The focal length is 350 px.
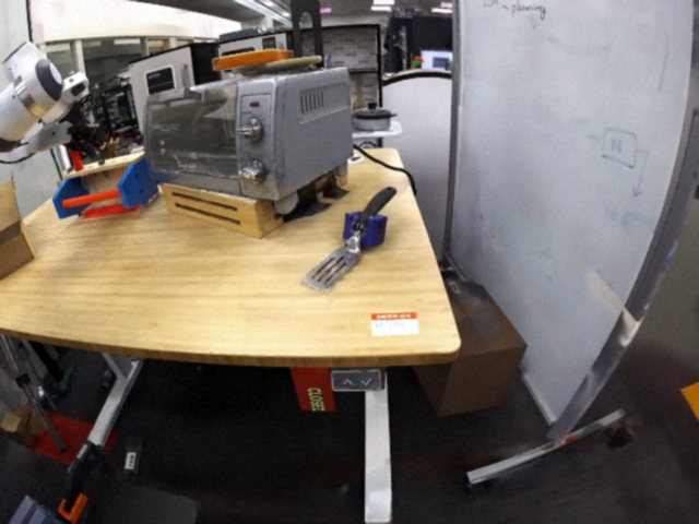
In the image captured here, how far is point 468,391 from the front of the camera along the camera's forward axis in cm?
104.9

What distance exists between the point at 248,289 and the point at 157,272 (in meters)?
0.175

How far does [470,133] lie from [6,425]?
2343 mm

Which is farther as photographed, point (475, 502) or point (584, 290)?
point (475, 502)

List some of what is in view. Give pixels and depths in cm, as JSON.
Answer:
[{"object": "metal spatula", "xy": [359, 223], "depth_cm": 49.8}, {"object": "wooden slatted crate", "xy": [262, 211], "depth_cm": 53.8}, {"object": "toy bread slice", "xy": [239, 58], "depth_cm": 44.6}, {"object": "silver toaster oven", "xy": [190, 135], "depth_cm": 53.6}, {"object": "plate", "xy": [305, 62], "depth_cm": 46.5}, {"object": "black bookend", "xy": [304, 8], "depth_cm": 51.3}]

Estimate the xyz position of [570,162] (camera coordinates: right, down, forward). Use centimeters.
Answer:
(56.9, -25.7, 74.0)

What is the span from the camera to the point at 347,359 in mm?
349

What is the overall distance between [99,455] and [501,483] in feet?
3.596

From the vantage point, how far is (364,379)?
364 mm

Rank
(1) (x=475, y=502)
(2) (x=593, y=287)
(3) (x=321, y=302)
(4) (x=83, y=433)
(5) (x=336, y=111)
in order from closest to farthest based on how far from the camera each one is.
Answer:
1. (3) (x=321, y=302)
2. (5) (x=336, y=111)
3. (2) (x=593, y=287)
4. (1) (x=475, y=502)
5. (4) (x=83, y=433)

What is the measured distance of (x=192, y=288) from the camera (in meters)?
0.450

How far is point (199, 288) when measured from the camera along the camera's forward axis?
0.450 metres

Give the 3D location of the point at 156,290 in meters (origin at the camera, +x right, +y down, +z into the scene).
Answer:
(-0.280, 0.042, 0.448)

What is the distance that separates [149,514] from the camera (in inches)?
10.25

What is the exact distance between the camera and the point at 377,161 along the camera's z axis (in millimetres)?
676

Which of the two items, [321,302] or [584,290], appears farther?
[584,290]

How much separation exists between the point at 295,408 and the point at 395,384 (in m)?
0.392

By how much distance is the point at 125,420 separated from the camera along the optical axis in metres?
1.093
